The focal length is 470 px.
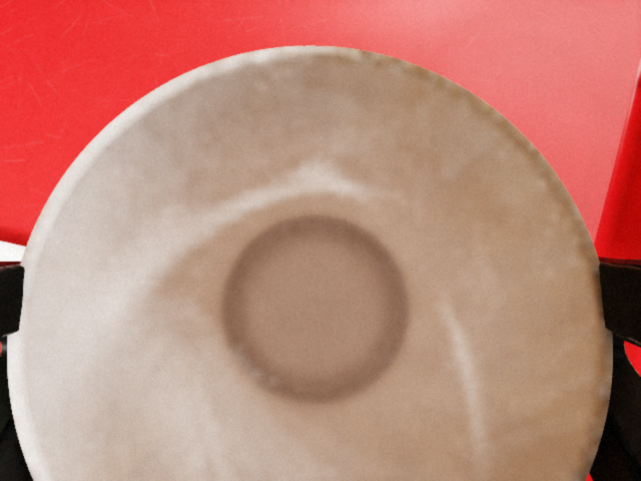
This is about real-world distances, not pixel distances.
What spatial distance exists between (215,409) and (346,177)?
0.059 m

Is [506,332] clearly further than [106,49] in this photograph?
No

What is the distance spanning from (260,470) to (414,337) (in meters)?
0.054

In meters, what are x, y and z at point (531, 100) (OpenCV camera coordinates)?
(0.068, -0.045, 0.152)

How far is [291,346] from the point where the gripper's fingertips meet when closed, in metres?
0.066

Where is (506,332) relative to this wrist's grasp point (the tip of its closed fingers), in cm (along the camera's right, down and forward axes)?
(3.3, 0.7, 0.4)

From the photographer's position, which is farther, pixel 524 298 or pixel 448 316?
pixel 448 316

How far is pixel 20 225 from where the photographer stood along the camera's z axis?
15.4cm

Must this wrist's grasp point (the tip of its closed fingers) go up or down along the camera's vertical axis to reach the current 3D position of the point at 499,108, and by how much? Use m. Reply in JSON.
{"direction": "up", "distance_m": 0.051}

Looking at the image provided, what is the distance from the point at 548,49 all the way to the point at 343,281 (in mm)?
100

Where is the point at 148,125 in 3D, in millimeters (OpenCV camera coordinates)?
(-23, -16, 65)

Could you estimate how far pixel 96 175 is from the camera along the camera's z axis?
6.4 cm

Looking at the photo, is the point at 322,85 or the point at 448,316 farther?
the point at 448,316

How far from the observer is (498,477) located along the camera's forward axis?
69 millimetres

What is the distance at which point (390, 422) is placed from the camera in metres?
0.107

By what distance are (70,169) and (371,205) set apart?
7.1cm

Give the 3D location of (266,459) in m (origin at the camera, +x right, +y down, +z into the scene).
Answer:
(-0.011, 0.045, 0.098)

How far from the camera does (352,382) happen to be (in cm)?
13.7

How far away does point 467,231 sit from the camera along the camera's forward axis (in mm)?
88

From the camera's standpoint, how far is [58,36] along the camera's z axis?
159mm

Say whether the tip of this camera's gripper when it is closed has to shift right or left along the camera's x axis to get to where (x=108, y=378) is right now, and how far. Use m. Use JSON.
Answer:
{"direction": "left", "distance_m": 0.033}

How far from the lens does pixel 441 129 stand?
2.77 inches

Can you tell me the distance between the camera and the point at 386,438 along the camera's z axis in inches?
3.99

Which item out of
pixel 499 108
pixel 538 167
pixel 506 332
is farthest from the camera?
pixel 499 108

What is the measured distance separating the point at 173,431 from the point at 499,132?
7.4 centimetres

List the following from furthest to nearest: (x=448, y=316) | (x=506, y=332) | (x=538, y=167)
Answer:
1. (x=448, y=316)
2. (x=506, y=332)
3. (x=538, y=167)

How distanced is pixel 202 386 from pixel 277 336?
3.6cm
